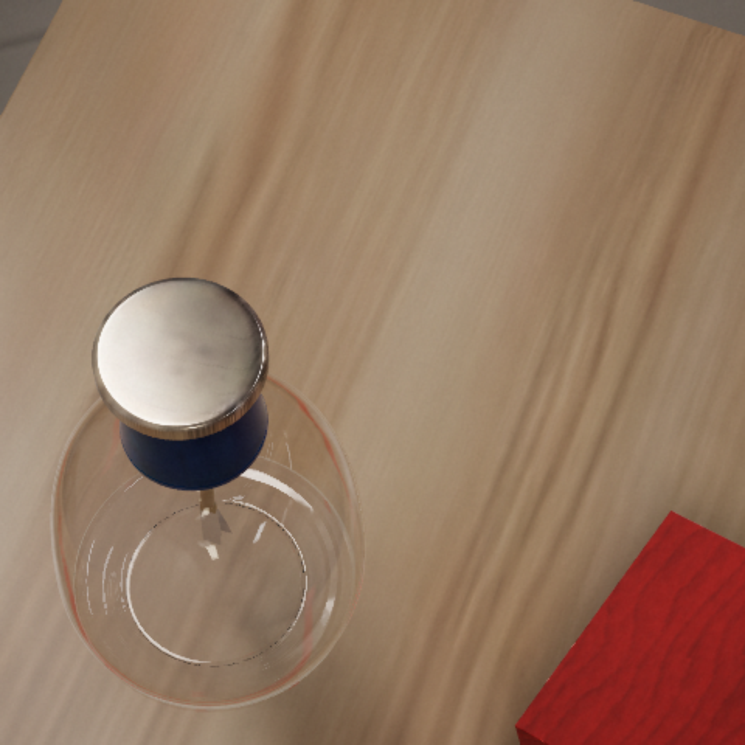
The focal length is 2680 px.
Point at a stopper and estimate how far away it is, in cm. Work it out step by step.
Pixel: (193, 362)
Endpoints: (180, 278), (180, 490)
Size in the image = 490 − 278 = 212 px
Real size ≈ 6.1 cm
Depth = focal length × real size / size in the image = 2680 × 6.1 / 212 = 77.1 cm
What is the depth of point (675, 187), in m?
0.93
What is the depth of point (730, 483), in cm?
88.0
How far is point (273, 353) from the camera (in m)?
0.90
